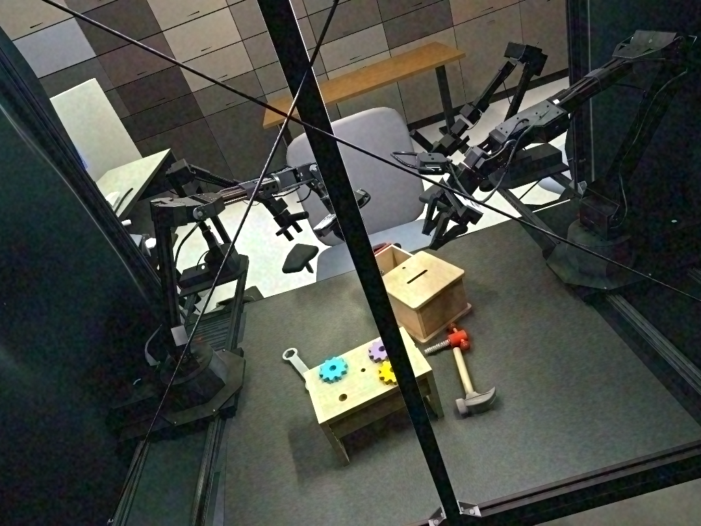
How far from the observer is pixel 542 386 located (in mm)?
807

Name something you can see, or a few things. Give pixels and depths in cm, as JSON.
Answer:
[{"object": "hammer", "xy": [480, 404], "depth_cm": 78.7}, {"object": "wooden bench", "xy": [342, 416], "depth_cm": 73.8}, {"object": "blue toy gear", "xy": [332, 363], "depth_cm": 82.0}]

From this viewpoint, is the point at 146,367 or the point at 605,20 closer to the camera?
the point at 605,20

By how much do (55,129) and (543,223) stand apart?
3.901 feet

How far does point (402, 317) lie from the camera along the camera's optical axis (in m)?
1.017

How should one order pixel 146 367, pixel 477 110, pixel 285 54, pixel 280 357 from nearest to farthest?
1. pixel 285 54
2. pixel 280 357
3. pixel 146 367
4. pixel 477 110

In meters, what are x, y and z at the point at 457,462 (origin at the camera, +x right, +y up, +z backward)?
(0.176, -0.327, -0.742)

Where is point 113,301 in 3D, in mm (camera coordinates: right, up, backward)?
(-567, -93, -1084)

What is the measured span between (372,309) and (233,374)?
70.5 centimetres

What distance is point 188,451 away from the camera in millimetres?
940

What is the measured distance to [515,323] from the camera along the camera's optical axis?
946 mm

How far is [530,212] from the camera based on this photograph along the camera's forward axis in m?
1.224

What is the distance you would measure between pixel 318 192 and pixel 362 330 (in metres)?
0.347

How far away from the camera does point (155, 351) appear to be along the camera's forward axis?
1241 mm

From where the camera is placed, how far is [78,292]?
100.6 centimetres

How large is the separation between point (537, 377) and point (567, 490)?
22.0 cm

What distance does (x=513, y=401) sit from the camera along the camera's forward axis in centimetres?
80.1

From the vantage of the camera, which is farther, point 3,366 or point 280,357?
point 280,357
